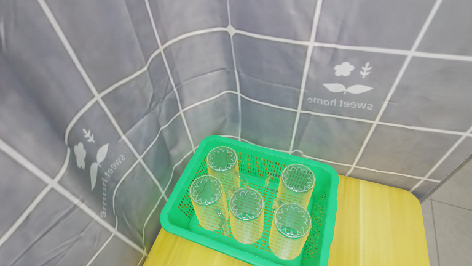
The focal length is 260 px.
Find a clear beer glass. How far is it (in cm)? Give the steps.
Location: (214, 206)
Opposite edges: (194, 209), (226, 203)
Apparent size = sqrt((226 - 194)^2 + (209 - 203)^2) = 33 px
Physical size: about 7.2 cm
Distance from the camera = focal length * physical size / apparent size = 260 * 7.2 / 33 = 56.7 cm
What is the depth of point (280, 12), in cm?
43.2
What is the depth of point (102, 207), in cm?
39.1
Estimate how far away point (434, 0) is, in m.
0.352
